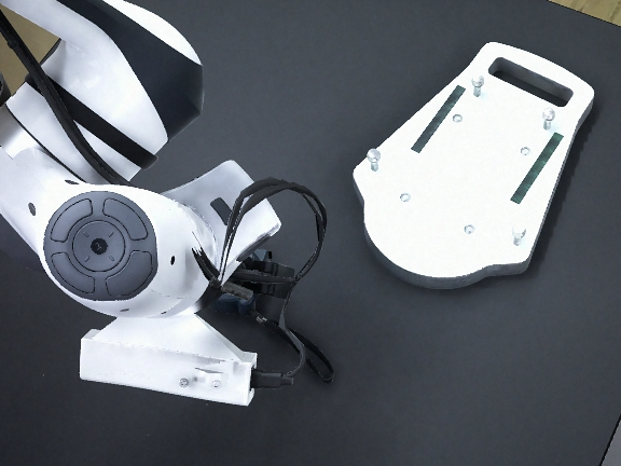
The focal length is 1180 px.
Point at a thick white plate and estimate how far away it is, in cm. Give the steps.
Pixel: (426, 179)
Endpoints: (390, 135), (551, 200)
Size in the image = √((551 − 390)² + (200 − 135)²) = 174 px
Actual size ≈ 17.0 cm
Distance = focal length × actual size ÷ size in the image = 1180 × 17.0 ÷ 174 = 115.3 cm
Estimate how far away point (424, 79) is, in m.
1.22
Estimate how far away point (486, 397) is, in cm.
104.4
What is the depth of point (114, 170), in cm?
78.4
